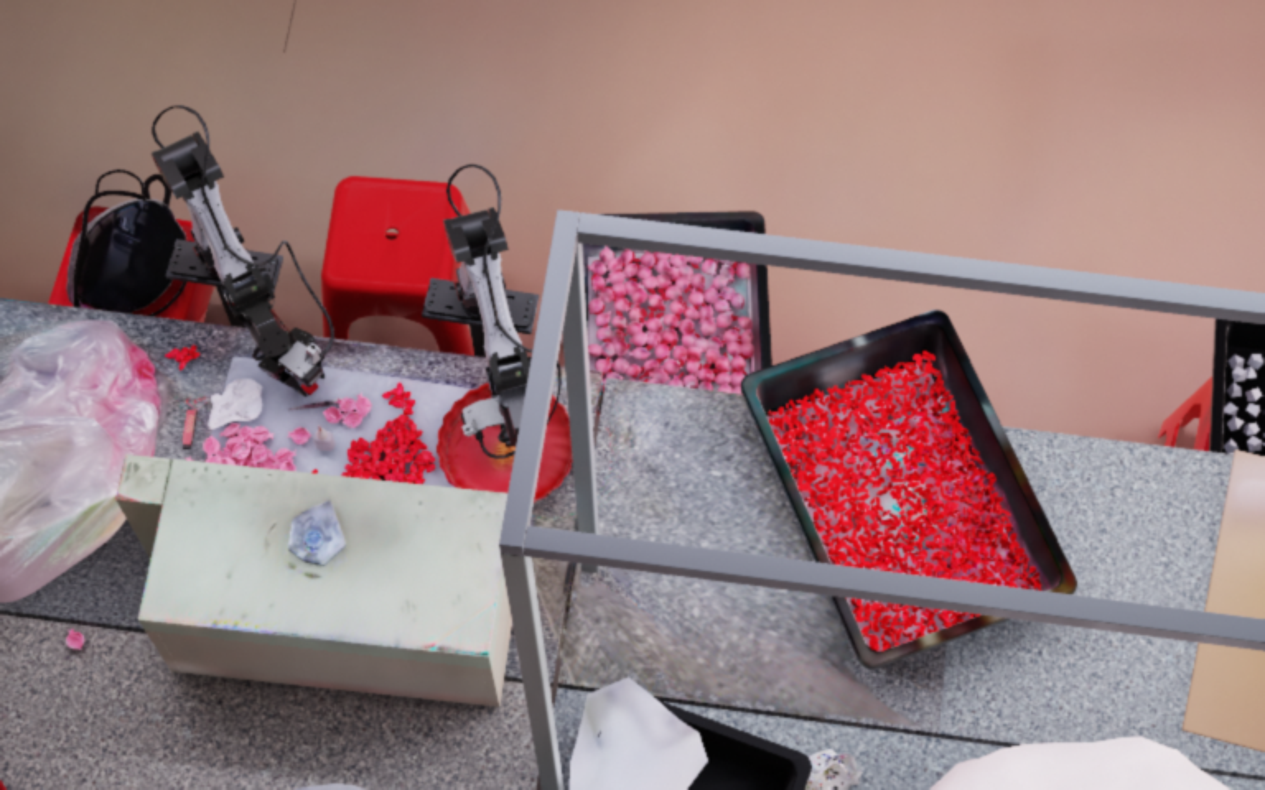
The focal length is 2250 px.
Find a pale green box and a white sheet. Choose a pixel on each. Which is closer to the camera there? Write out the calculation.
Pale green box: pixel (272, 622), depth ≈ 369.7 cm
White sheet: pixel (236, 395), depth ≈ 416.7 cm
Depths: 369.7 < 416.7
Answer: pale green box
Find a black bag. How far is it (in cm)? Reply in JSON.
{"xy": [101, 255], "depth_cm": 448.8}
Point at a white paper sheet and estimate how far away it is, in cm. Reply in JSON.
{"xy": [310, 418], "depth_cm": 415.9}
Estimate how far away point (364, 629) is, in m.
3.69
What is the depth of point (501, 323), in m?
3.84
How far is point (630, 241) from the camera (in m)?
2.87
